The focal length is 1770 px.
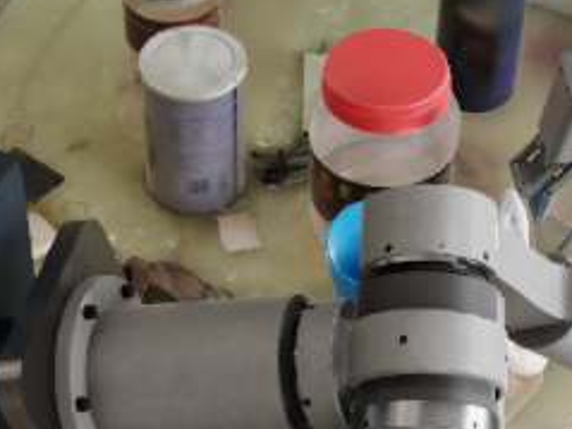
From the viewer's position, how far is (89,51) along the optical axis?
1.96 metres

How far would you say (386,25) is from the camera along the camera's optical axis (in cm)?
199.6

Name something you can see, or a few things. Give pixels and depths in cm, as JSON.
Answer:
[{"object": "large clear jar", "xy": [369, 75], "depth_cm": 163.4}, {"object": "grey canister", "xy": [207, 171], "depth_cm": 173.9}, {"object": "black container", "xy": [482, 85], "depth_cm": 186.3}]

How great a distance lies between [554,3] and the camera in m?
2.01

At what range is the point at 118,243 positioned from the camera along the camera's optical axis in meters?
1.76

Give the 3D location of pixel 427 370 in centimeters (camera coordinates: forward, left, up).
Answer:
(89.7, -7.2, -7.9)

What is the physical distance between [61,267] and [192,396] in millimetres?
106

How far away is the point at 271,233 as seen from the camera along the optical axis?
1.77 meters

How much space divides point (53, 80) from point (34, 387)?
1025 mm

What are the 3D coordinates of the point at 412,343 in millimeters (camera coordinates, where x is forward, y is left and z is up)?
(902, -65, -66)

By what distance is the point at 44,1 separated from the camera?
2.02 metres

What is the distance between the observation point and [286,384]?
94.5 cm

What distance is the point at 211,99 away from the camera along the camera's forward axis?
5.492 feet

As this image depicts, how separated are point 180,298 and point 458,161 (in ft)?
1.17
